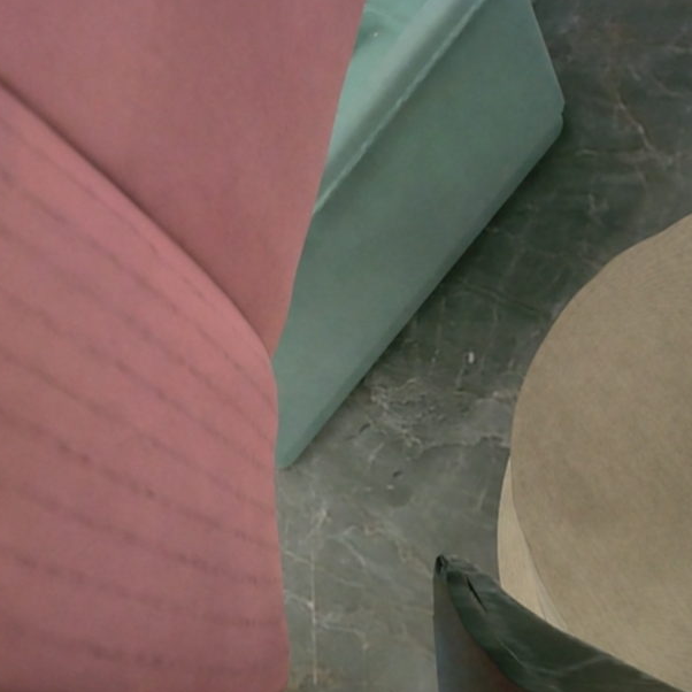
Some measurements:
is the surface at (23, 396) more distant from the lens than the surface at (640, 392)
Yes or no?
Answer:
No.
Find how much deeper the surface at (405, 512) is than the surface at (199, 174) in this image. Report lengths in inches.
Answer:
13.2 inches.
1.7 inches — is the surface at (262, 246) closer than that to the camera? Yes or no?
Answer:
No.
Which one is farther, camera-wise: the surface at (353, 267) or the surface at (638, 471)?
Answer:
The surface at (353, 267).
